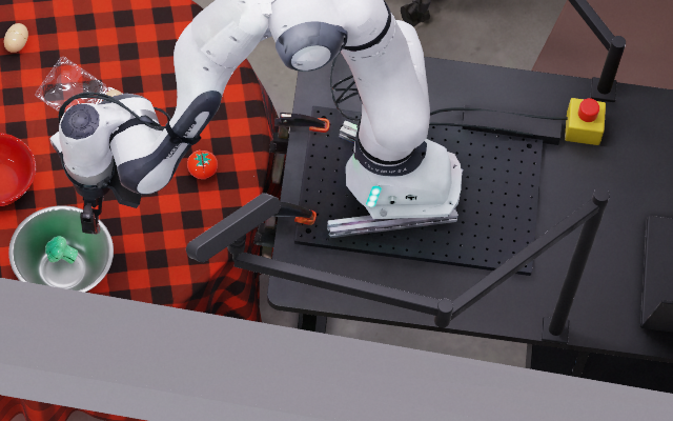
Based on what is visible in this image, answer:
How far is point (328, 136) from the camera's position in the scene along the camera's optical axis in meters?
4.710

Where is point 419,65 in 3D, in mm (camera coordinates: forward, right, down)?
(4301, 148, -258)

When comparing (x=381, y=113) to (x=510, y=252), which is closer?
(x=381, y=113)

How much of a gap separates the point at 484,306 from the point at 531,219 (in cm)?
20.9

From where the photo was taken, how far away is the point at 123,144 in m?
4.183

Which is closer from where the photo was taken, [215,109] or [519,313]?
[215,109]

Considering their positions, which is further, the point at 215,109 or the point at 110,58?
the point at 110,58

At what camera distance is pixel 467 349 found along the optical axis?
5.456m

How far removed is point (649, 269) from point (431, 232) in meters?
0.422

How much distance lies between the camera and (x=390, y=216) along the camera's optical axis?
4564 mm

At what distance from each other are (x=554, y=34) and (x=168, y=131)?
1471 millimetres

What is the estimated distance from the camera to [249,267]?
156.36 inches

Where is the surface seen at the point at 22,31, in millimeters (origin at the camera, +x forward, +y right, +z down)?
(4859, -634, -362)

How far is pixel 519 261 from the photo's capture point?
403.1cm

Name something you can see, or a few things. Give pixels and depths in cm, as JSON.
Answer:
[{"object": "emergency stop button", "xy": [583, 121], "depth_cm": 471.1}, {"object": "red tomato", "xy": [209, 169], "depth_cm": 473.1}]

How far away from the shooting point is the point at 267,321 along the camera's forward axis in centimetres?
545.6

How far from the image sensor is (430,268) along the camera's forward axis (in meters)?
4.590

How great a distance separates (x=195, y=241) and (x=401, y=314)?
76.8 centimetres
